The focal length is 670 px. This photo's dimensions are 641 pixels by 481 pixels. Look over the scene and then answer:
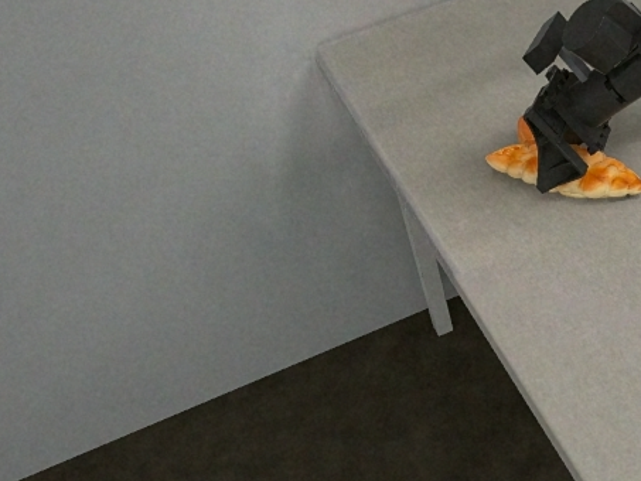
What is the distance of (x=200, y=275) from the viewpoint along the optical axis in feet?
4.99

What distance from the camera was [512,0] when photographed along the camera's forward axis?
3.917 feet

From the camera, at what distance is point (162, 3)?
1.16 meters

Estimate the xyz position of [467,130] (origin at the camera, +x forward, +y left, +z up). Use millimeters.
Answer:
(959, -216, 158)

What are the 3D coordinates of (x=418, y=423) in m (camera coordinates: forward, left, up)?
(1.538, -0.232, -0.427)

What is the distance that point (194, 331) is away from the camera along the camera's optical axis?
161.9cm

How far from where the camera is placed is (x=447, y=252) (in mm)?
801

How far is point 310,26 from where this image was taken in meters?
1.23

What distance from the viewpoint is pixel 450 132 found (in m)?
0.97

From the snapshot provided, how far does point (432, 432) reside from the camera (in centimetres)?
151.1

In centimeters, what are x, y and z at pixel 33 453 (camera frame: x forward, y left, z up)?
(173.4, 64.1, -50.1)

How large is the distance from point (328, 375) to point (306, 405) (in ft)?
0.31

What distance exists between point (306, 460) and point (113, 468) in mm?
471

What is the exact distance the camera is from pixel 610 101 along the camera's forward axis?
2.306 feet
